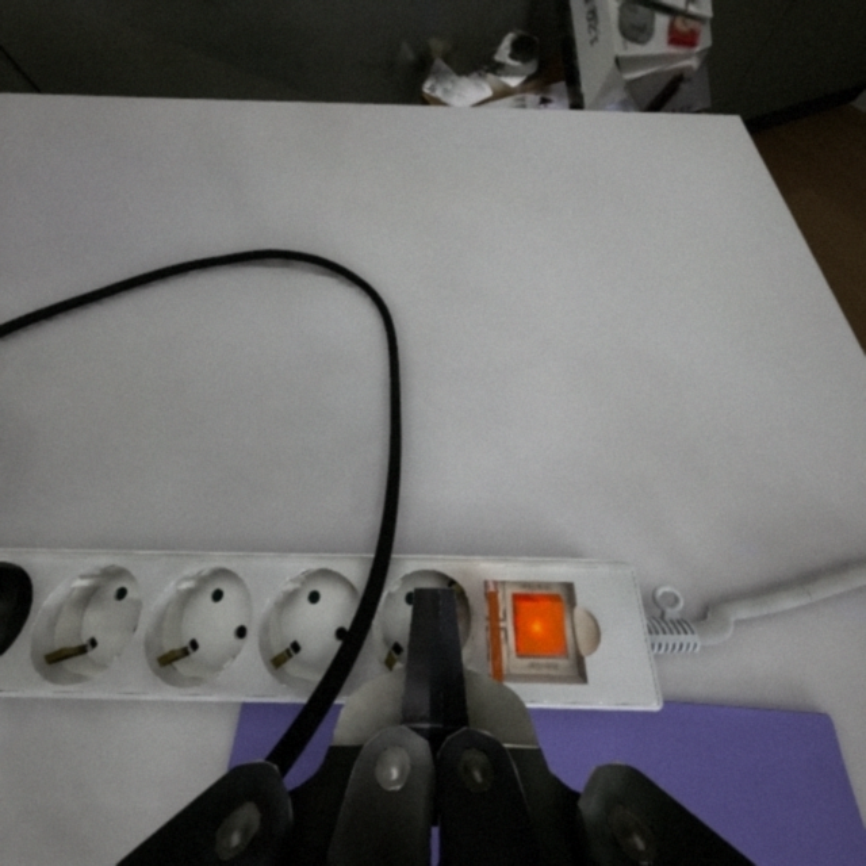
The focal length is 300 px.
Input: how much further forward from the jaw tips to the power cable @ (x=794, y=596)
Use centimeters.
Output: Still 5.0 cm.
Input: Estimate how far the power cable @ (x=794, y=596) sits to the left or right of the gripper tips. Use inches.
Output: It's 6.7 in to the right.
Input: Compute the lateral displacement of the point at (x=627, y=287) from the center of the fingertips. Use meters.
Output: It comes to 0.142 m to the right.
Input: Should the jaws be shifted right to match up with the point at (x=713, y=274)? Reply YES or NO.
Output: YES
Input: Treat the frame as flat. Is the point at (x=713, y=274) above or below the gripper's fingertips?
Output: In the frame, the point at (x=713, y=274) is above the gripper's fingertips.
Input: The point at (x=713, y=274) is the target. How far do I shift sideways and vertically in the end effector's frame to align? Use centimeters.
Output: It's 21.0 cm to the right and 15.1 cm up.
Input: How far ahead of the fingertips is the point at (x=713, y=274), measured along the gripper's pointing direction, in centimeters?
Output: About 16.2 cm, forward only.
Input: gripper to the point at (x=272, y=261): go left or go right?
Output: Left!
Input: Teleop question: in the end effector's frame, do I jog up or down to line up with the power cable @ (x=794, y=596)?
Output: You'd move down.
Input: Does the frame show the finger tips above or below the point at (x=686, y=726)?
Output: In the frame, the finger tips are above the point at (x=686, y=726).
